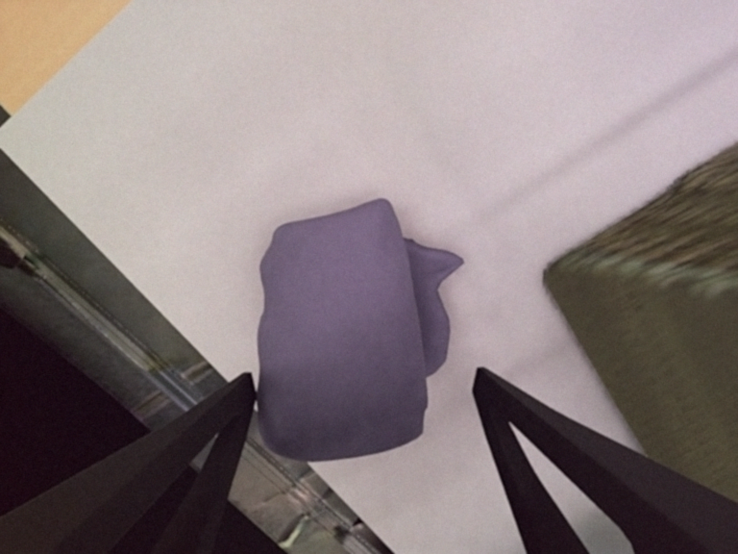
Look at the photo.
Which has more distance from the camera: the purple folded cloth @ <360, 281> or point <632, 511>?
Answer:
the purple folded cloth @ <360, 281>
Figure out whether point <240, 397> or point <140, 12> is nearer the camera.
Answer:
point <240, 397>
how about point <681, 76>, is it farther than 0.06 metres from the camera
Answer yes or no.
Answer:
yes
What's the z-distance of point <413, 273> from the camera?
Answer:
0.130 metres
